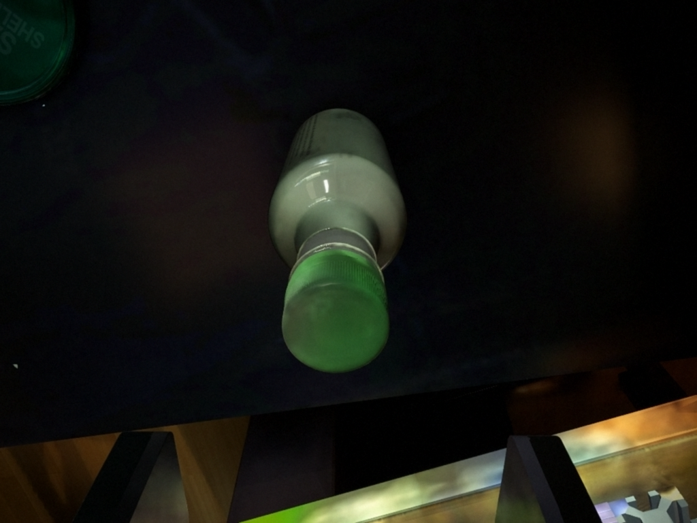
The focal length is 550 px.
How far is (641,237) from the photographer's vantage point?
0.298m

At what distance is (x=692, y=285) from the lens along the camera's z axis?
0.310 metres

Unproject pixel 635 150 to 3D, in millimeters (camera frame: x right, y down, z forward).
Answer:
(145, -56, 277)

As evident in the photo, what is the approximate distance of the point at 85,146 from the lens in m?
0.273

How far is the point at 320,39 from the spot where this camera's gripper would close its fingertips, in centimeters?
21.1

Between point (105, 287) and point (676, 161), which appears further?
point (105, 287)

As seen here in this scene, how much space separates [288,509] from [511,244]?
215 millimetres

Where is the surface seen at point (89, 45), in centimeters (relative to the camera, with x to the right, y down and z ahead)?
(-12.0, -10.0, 25.4)

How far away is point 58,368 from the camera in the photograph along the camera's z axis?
329mm

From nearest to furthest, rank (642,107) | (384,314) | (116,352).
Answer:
1. (384,314)
2. (642,107)
3. (116,352)

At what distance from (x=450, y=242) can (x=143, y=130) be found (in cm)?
16.8

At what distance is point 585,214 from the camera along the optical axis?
0.292 m

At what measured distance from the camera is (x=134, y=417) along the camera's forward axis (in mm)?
346

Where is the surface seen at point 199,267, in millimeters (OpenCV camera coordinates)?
(-82, 4, 302)

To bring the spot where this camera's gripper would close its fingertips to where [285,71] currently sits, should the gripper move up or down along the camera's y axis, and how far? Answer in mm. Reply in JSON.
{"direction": "up", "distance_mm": 124}

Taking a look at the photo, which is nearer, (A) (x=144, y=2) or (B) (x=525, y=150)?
(A) (x=144, y=2)

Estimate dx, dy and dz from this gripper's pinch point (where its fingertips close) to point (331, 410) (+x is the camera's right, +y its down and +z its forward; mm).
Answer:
(-14, 100, 401)

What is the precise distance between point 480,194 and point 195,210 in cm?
14.9

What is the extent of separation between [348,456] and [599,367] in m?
0.240

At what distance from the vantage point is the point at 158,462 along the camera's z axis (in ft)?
0.262

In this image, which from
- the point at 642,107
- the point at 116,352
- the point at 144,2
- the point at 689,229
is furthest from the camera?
the point at 116,352

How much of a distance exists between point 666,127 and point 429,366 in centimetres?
18.0

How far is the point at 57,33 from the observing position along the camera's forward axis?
0.807 feet

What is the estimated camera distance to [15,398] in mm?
338

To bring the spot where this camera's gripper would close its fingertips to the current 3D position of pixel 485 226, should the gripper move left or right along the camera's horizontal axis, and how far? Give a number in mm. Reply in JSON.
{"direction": "right", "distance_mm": 75}

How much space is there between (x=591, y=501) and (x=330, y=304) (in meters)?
0.067
